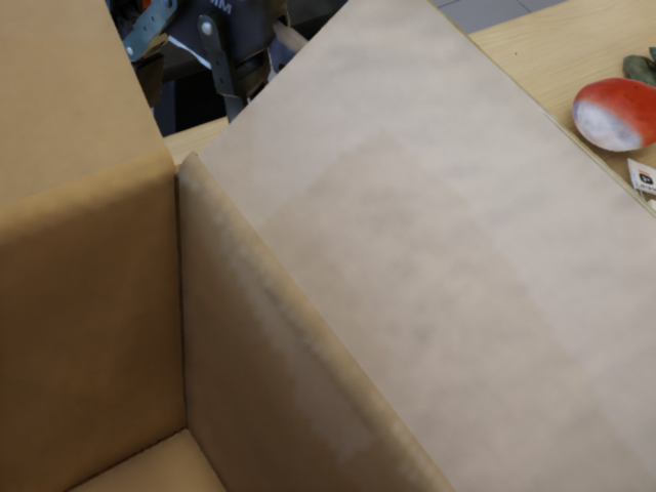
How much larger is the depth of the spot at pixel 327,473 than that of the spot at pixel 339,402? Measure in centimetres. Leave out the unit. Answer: 4.4
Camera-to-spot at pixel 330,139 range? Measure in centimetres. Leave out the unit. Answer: 26.3
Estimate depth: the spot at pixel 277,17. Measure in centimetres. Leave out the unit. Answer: 37.2
